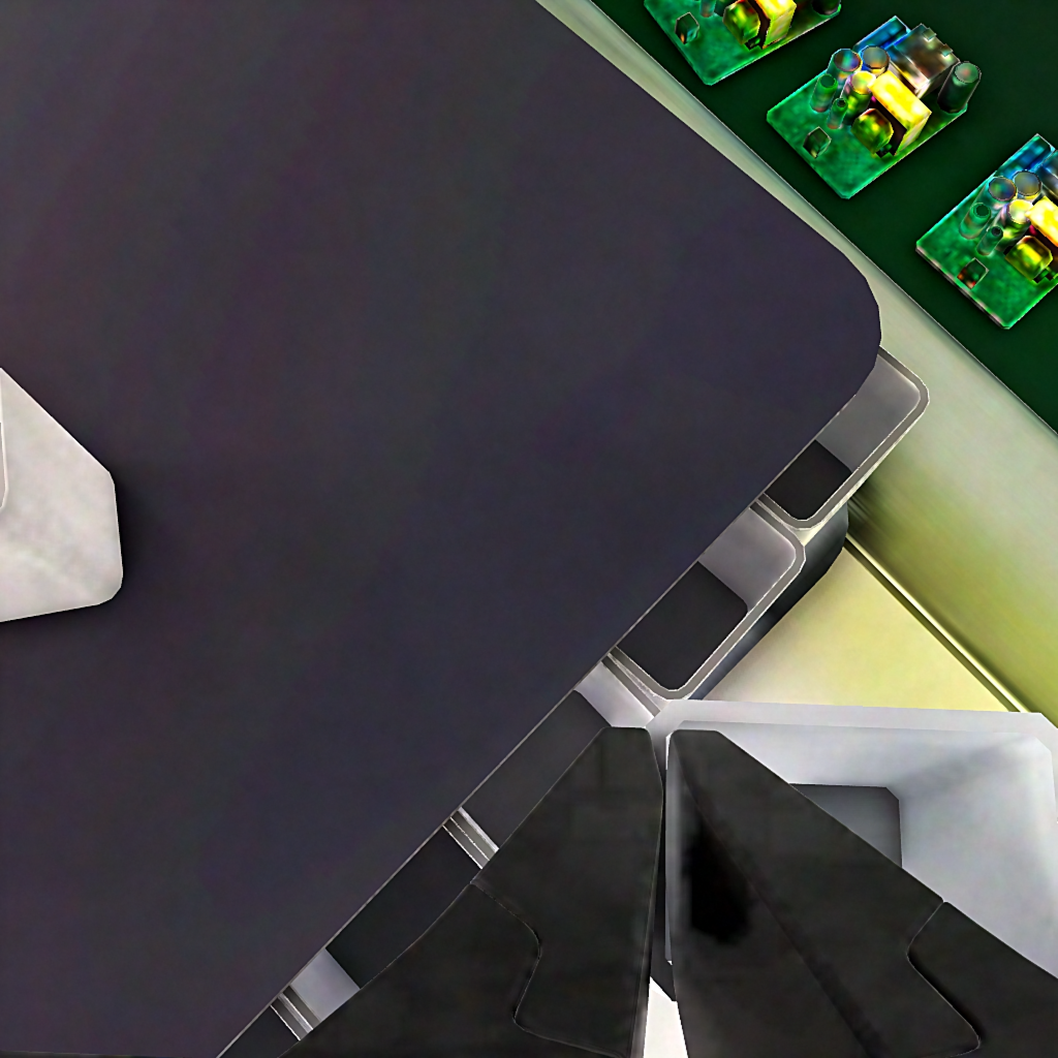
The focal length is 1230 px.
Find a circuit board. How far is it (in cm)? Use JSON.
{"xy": [833, 123], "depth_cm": 30.3}
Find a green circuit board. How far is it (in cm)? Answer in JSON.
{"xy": [1000, 227], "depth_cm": 29.0}
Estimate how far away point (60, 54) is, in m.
0.229
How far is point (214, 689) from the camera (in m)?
0.197
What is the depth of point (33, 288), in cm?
21.6
